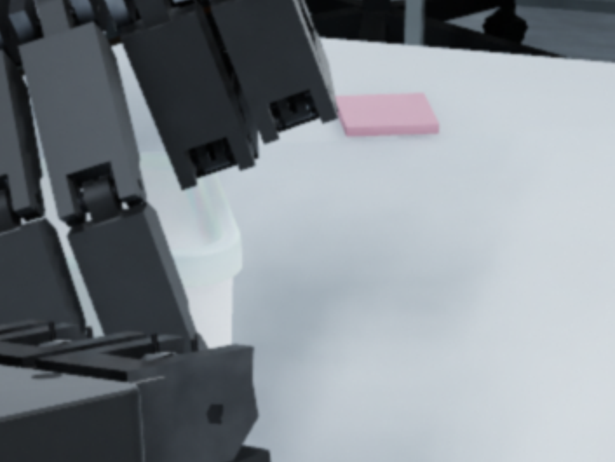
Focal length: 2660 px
relative depth the surface at (612, 321) wrt the surface at (243, 394): 81 cm
relative depth the surface at (368, 140) wrt the surface at (51, 227): 68 cm
relative depth the surface at (453, 105) wrt the surface at (371, 394): 36 cm
lens-to-surface at (37, 189) distance: 81 cm
est. distance the surface at (37, 189) to the surface at (243, 394): 36 cm
